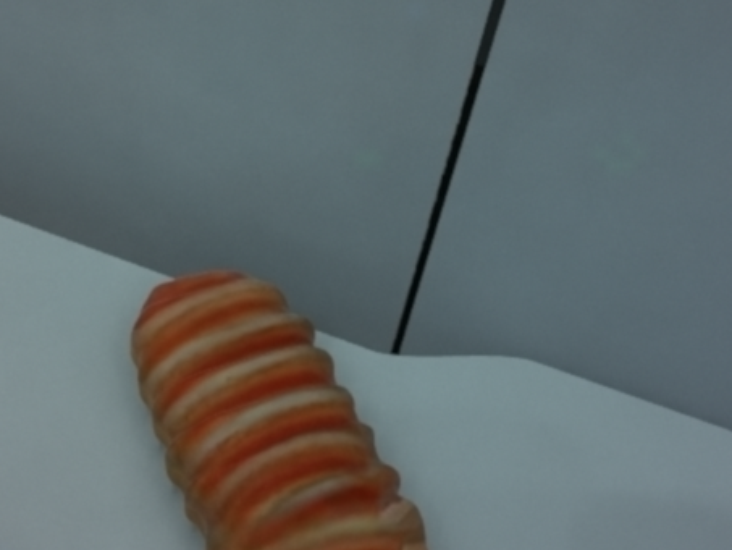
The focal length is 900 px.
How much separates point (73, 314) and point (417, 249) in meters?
0.139

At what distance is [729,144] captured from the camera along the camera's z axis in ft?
0.979

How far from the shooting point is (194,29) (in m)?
0.329

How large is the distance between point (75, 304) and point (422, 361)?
141 millimetres

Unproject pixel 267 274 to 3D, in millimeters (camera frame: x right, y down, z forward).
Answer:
(-44, 0, 395)

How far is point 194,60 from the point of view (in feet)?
1.106

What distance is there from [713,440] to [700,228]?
0.091 metres

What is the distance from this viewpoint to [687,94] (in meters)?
0.292

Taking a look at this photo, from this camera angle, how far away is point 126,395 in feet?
1.061

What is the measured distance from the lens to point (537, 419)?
13.83 inches

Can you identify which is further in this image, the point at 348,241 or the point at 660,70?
the point at 348,241

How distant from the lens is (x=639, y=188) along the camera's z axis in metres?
0.317

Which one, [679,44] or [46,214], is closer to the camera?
[679,44]

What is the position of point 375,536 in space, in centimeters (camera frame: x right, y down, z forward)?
(0.3, 7.6, 26.2)

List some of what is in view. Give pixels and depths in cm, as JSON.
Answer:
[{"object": "orange ridged bread", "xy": [332, 526], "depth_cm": 26.0}]

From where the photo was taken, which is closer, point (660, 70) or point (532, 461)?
point (660, 70)

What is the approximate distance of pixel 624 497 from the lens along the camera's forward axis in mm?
332

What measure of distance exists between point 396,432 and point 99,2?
19.6 centimetres
